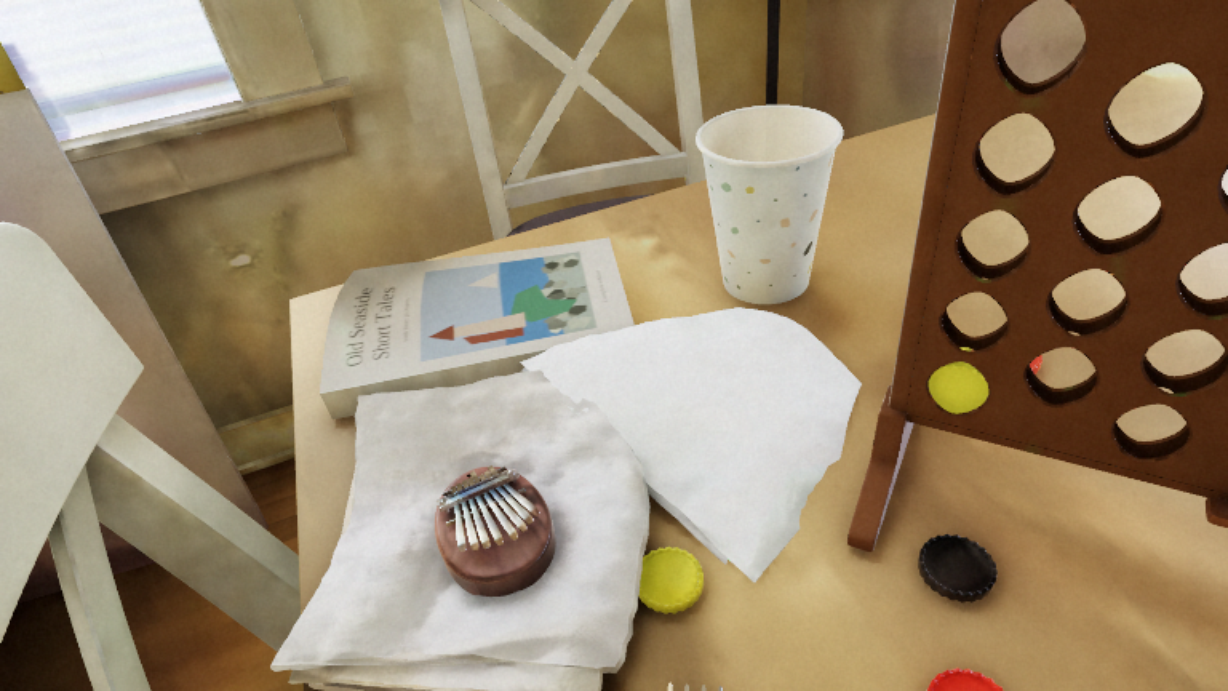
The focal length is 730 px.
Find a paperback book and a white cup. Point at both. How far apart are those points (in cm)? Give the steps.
Paperback book: at (488, 306), depth: about 48.3 cm
White cup: at (777, 194), depth: about 43.5 cm
Gap in the image plane: about 19.3 cm
Depth gap = 48.3 - 43.5 = 4.8 cm
Total distance = sqrt(gap in the image plane^2 + depth gap^2) = sqrt(19.3^2 + 4.8^2) = 19.9 cm
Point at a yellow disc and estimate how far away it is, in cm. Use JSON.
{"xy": [681, 583], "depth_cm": 33.3}
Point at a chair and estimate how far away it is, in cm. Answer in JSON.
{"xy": [512, 189], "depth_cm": 115.7}
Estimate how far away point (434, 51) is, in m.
1.19
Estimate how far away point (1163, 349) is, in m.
0.42
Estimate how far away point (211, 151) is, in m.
1.14
